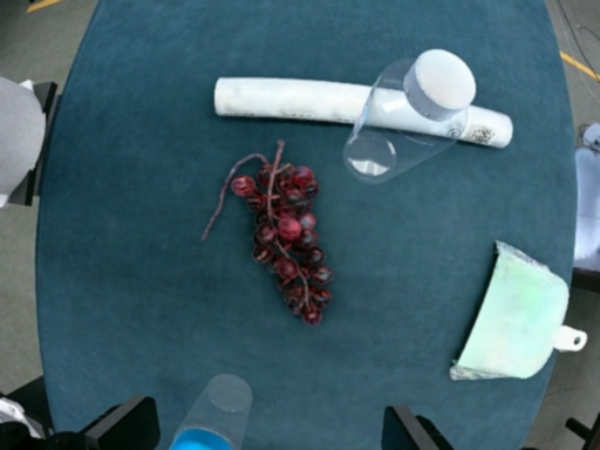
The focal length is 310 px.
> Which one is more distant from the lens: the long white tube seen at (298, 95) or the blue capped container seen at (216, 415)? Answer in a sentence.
I'd go with the long white tube.
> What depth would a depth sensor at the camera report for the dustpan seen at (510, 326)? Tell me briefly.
Depth: 10.5 in.
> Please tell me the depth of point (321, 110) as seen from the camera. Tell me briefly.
10.4 in.
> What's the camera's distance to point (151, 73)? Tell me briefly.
Close to 11.7 in.
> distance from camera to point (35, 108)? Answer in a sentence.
That's 10.8 in.
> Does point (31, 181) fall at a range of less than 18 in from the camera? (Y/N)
Y
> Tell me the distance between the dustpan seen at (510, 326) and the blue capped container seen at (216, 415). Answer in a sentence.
My estimate is 12.1 in.
